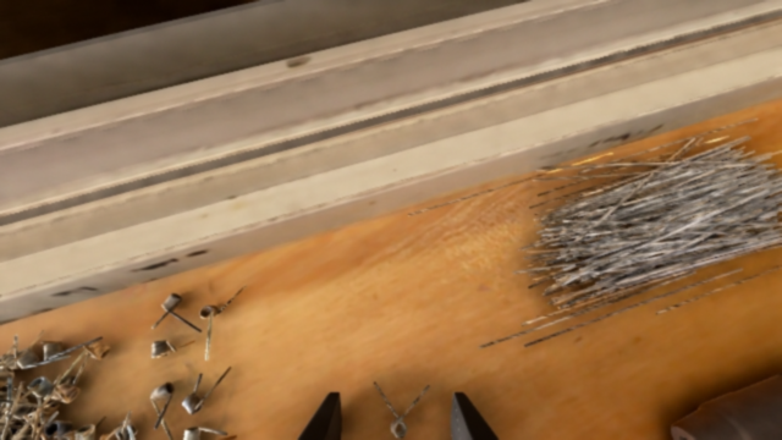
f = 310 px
[INFO] vertical TCP jog to the spring @ (50, 351) in wrist frame: Up: 1.2 centimeters.
[INFO] finger alignment to point (582, 98): Right: 7.7 centimeters / up: 8.7 centimeters.
[INFO] Image vertical correction to aim the fingers at point (655, 339): Up.
